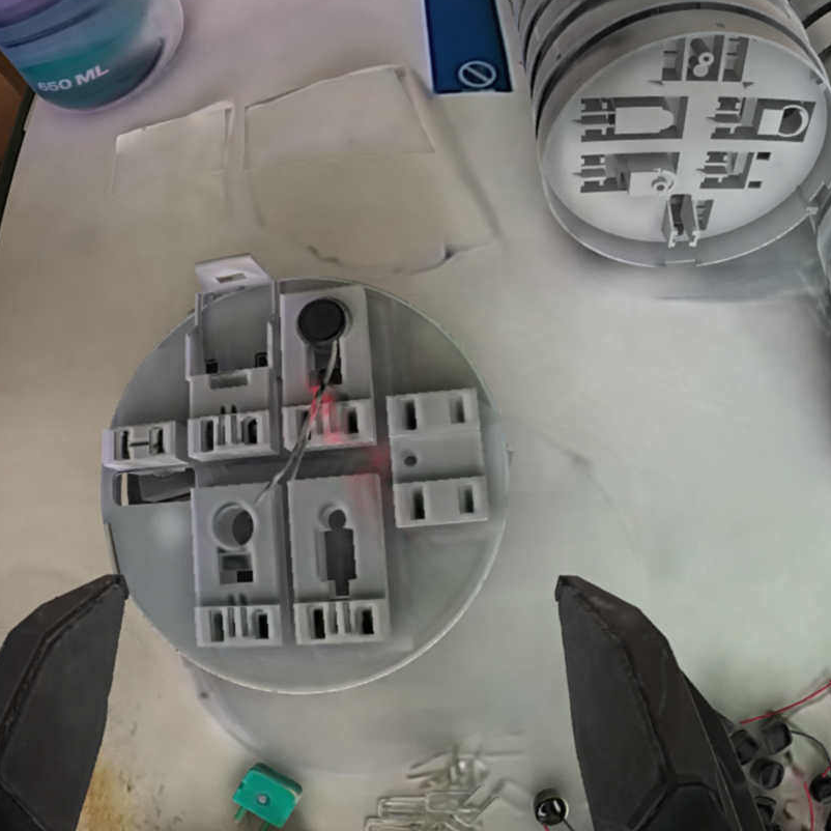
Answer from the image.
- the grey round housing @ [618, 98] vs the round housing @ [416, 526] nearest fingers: the round housing
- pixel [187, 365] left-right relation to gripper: left
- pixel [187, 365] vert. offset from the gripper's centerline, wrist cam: up: 23 mm
